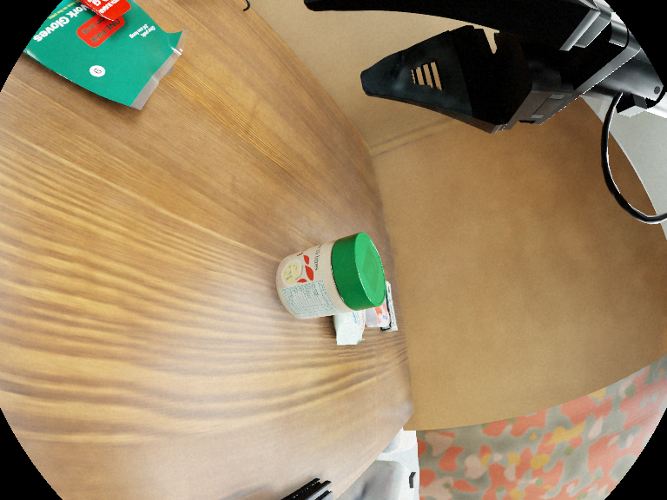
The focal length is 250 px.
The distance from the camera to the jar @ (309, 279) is 20.8 centimeters.
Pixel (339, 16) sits 38.3 centimeters from the camera.
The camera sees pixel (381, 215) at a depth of 65.6 centimeters.
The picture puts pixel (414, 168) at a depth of 68.6 centimeters.
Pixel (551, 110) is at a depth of 7.3 centimeters.
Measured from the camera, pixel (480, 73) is 9.9 centimeters away.
